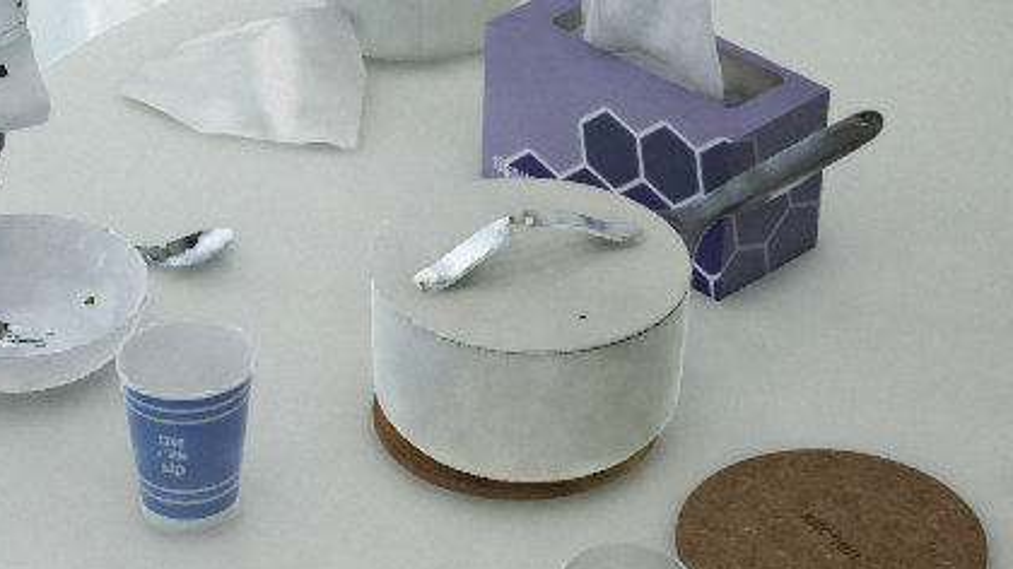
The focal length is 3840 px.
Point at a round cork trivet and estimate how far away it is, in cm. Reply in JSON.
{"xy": [826, 558], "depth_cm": 235.3}
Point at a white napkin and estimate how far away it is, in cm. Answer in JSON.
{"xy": [280, 85], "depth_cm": 281.8}
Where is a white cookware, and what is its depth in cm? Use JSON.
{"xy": [466, 276], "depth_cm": 240.4}
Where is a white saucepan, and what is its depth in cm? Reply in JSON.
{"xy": [522, 411], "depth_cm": 236.7}
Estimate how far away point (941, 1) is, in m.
2.925
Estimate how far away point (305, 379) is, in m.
2.545
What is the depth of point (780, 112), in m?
2.558
